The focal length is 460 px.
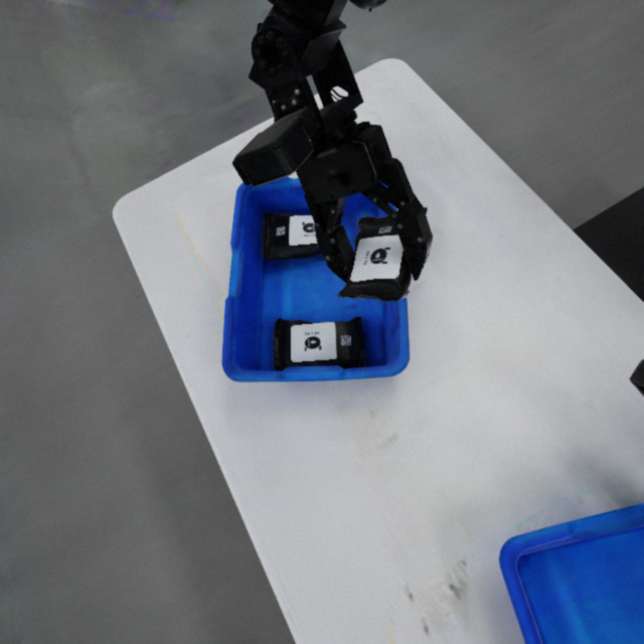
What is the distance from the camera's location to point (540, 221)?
691 millimetres

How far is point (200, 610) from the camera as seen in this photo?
1231 millimetres

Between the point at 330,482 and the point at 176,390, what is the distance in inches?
40.02

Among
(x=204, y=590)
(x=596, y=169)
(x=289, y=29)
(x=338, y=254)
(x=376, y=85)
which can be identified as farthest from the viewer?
(x=596, y=169)

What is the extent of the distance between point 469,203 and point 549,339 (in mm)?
244

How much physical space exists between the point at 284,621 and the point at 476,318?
3.296 feet

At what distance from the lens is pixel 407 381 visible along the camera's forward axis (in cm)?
62.8

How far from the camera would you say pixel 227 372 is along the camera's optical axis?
58.4cm

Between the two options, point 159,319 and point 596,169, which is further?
point 596,169

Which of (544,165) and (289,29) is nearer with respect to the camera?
(289,29)

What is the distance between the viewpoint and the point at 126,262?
1.718 m

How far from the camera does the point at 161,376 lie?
151.4 cm

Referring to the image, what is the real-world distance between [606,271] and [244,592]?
3.811 ft

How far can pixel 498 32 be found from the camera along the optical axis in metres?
1.898

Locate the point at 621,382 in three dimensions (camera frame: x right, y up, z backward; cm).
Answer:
(38.3, -7.8, -58.7)

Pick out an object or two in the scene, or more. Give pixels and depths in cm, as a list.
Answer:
- black packet (375, 260): 49.7 cm

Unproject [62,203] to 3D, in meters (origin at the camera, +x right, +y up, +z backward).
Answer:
(-1.060, 0.484, -1.880)

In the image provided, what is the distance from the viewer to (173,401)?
1.474 m
